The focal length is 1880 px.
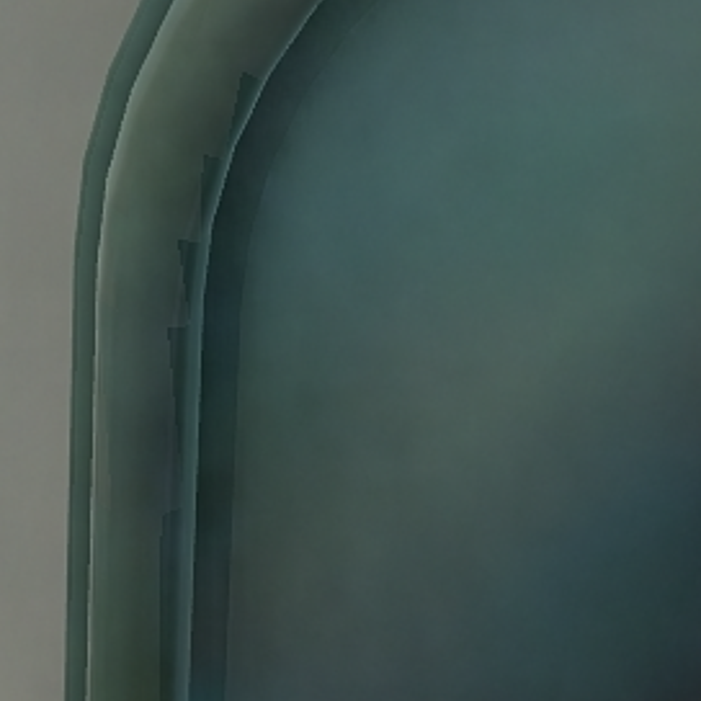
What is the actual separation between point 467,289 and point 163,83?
0.02 meters

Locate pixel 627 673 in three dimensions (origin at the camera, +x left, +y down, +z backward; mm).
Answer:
(-14, 16, -97)

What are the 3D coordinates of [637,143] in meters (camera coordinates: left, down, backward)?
(-0.013, -0.010, -0.089)

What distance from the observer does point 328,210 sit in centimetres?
8.9

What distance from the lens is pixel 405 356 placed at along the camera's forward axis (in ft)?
0.30

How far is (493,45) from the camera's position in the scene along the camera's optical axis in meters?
0.09

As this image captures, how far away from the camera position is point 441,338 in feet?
0.30

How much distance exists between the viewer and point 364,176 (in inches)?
3.47

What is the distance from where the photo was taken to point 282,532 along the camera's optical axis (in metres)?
0.09

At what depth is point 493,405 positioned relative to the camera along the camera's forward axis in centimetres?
9.2

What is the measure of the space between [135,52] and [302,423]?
2.0 centimetres

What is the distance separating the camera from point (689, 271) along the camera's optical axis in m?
0.09

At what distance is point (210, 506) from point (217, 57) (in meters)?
0.02

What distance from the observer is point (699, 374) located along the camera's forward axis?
0.09 m

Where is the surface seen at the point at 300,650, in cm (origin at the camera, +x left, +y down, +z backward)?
(0.3, 1.5, -9.5)

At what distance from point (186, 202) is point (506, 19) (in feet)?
0.06

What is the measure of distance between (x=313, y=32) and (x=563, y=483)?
0.03 meters
